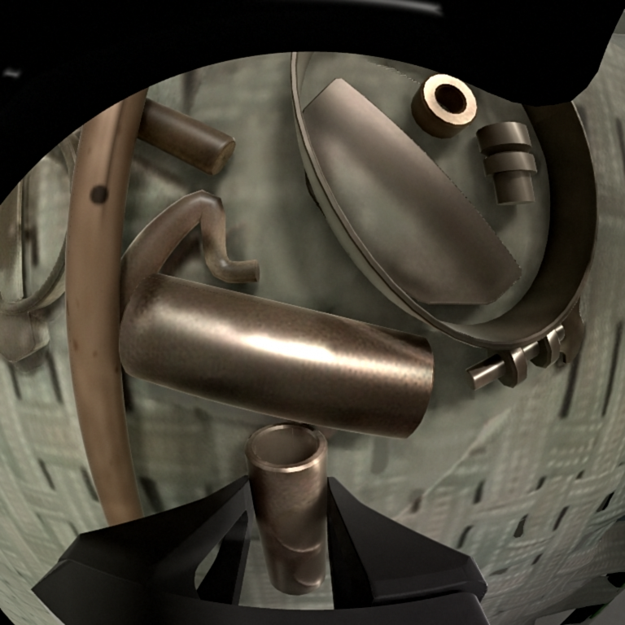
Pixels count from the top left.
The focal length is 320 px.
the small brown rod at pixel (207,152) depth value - 92 millimetres.
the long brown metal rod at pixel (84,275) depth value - 81 millimetres.
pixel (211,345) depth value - 91 millimetres.
